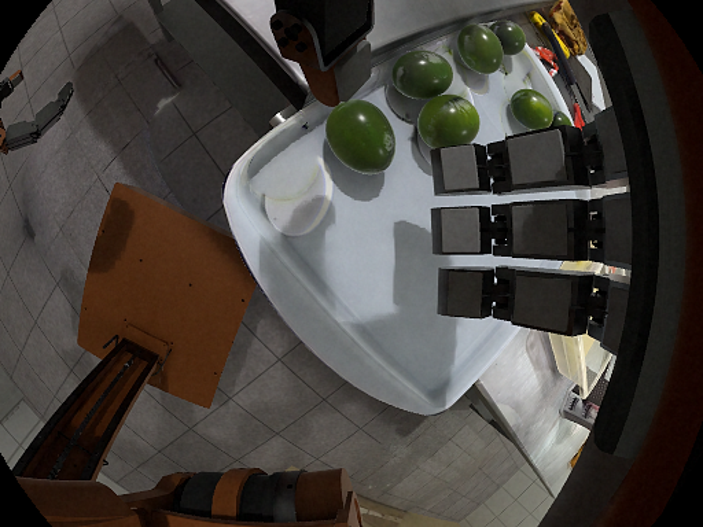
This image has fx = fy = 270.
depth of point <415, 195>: 234mm
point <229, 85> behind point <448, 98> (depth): 567mm
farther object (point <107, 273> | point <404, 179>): Point <107, 273>
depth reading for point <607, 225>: 81mm
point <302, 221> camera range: 208mm
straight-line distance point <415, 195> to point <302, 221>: 102mm
